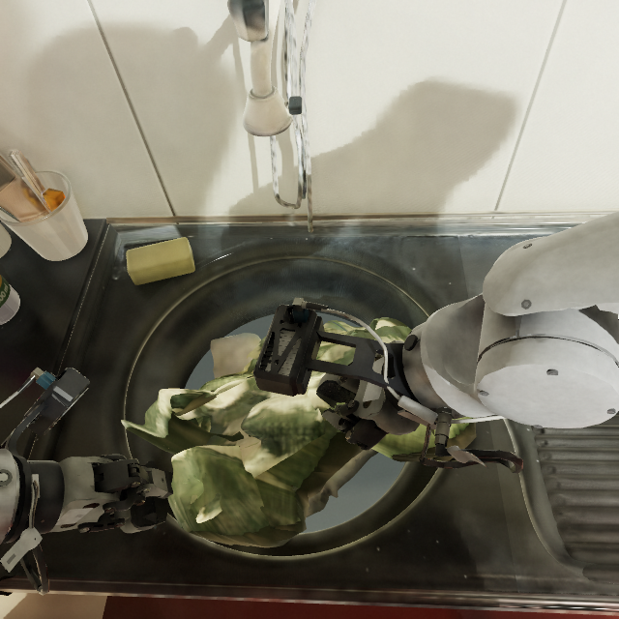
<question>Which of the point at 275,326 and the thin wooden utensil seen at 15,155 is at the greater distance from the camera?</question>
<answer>The thin wooden utensil seen at 15,155.</answer>
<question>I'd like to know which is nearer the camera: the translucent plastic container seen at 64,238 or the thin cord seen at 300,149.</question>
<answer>The thin cord.</answer>
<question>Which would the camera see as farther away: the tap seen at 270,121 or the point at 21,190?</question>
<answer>The point at 21,190.</answer>
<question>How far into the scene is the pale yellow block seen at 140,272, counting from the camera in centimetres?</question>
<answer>72.4 centimetres.</answer>
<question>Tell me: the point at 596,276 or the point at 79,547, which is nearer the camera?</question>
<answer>The point at 596,276.</answer>
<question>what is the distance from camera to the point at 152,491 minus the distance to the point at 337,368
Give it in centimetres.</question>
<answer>9.5 centimetres.</answer>
